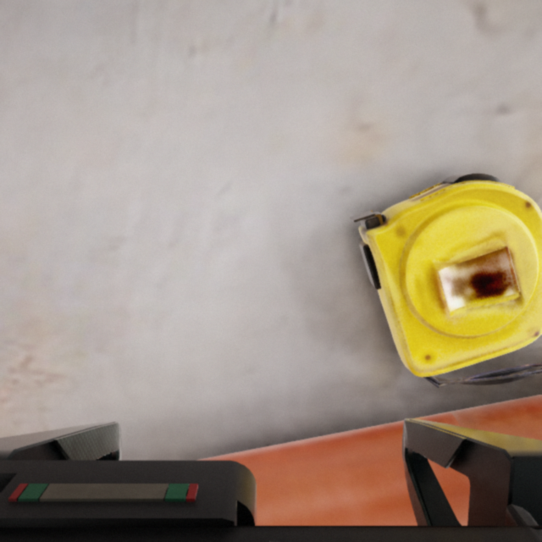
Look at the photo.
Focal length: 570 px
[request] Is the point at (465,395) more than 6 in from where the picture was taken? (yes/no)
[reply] yes
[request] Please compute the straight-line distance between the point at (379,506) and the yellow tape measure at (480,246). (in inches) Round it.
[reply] 5 in
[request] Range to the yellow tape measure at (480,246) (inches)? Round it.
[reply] 9 in
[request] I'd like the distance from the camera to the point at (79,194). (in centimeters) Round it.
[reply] 28 cm
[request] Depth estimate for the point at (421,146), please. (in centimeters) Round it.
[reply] 27 cm
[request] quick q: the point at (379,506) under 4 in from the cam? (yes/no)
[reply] no
